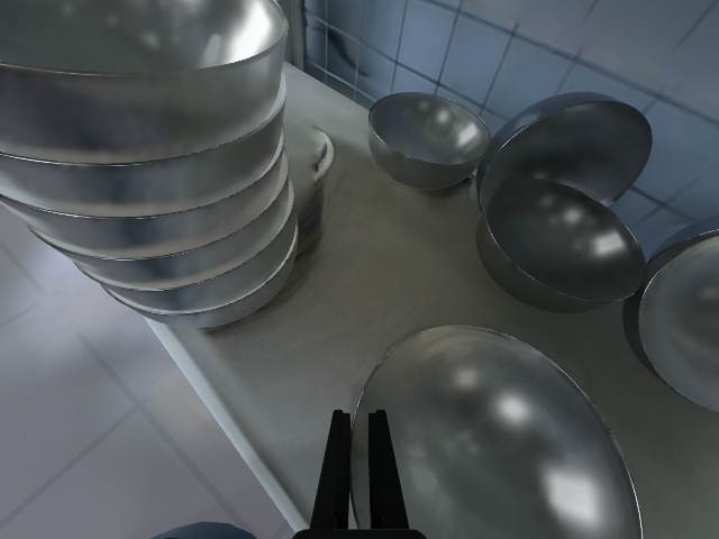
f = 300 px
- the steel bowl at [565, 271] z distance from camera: 24.8 centimeters
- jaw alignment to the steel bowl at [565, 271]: 17.1 centimeters to the right / 3.2 centimeters up
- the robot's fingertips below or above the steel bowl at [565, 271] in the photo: below
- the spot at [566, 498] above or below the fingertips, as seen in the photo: below
